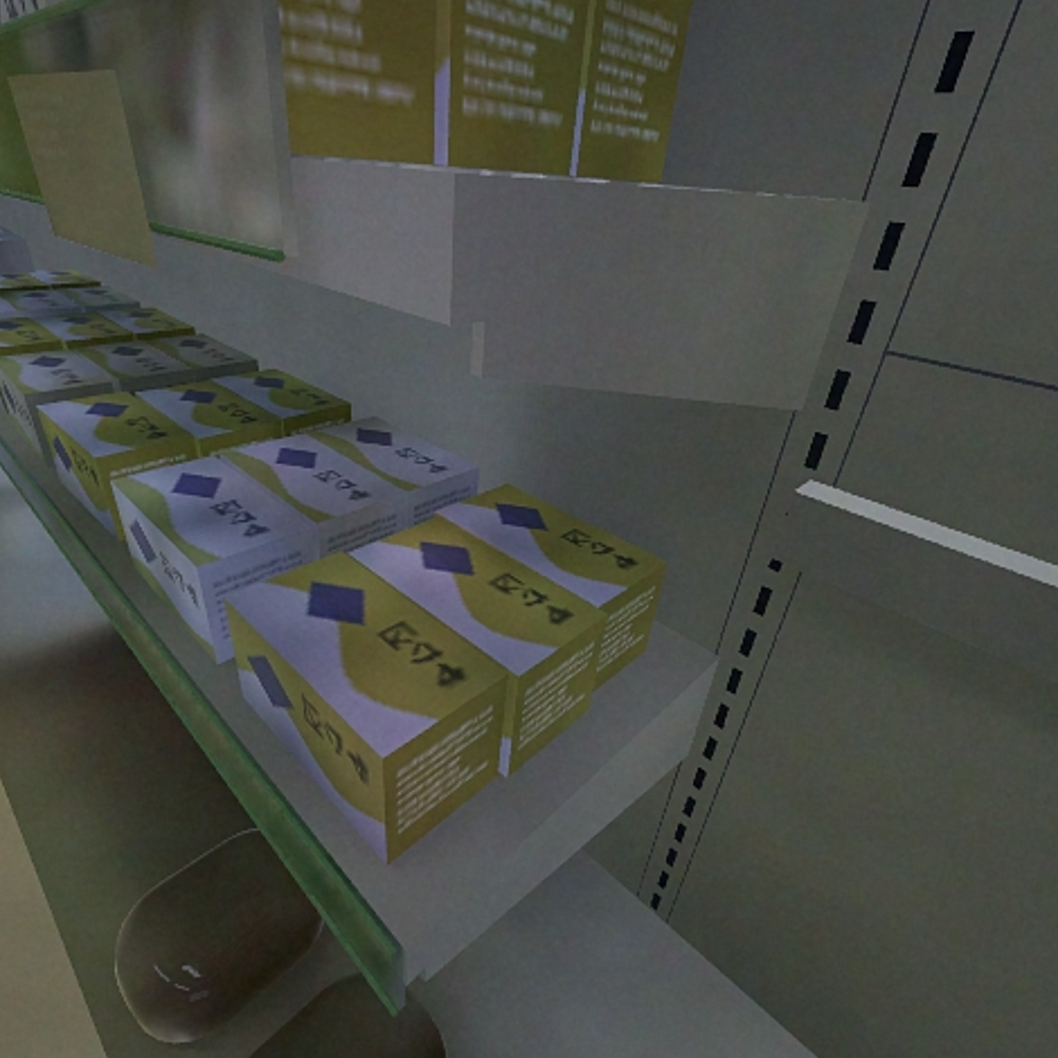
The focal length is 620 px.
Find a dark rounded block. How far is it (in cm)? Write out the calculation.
Location: (165, 982)
Opposite edges: (164, 878), (252, 1001)
Apparent size = √((252 - 164)² + (1001 - 878)²) = 151 px
Actual size ≈ 8.8 cm
Depth = focal length · actual size / apparent size = 620 · 8.8 / 151 = 36.1 cm
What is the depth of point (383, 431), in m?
0.406
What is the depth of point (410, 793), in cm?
20.4
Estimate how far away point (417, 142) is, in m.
0.161
